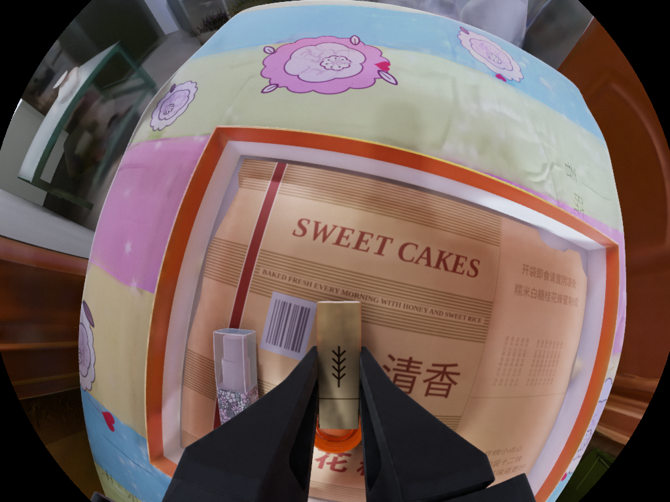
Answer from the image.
Looking through the camera, the gold lipstick @ (x=343, y=387) is about 90 mm away.
From the look of it, point (x=181, y=253) is 117 mm from the camera.
Comparing point (x=364, y=420) with point (x=495, y=181), the object at greater depth is point (x=495, y=181).
Along the camera's viewing axis, point (x=371, y=333) is 124 mm out.
From where the picture was taken, point (x=362, y=182) is about 140 mm away.
Point (x=159, y=449) sits 92 mm from the camera.
From the viewpoint of this photo, point (x=248, y=186) is 144 mm away.
